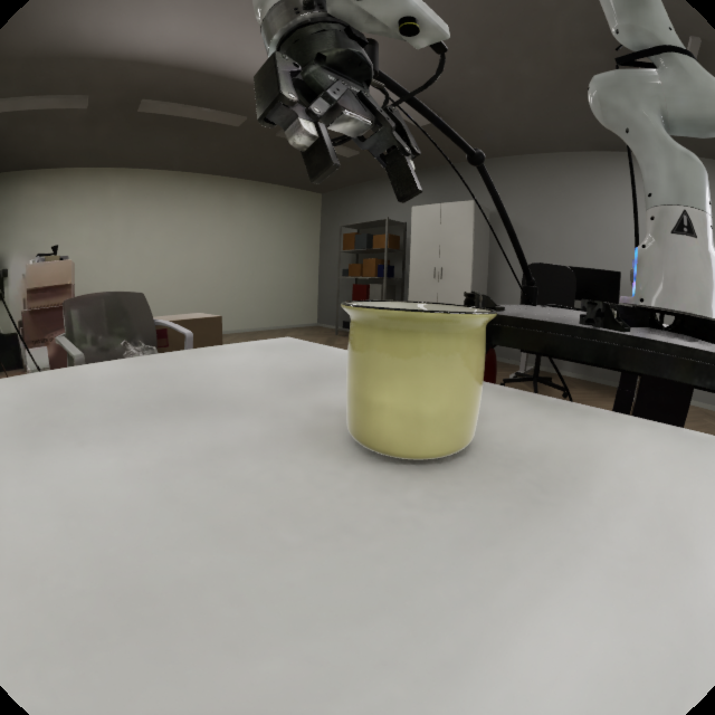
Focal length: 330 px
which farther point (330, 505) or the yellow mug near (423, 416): the yellow mug near (423, 416)
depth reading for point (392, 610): 86 mm
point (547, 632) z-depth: 68 mm
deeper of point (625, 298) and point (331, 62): point (625, 298)
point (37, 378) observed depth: 284 mm
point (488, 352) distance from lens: 416 mm
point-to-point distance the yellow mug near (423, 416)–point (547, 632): 120 mm
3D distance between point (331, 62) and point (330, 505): 296 mm
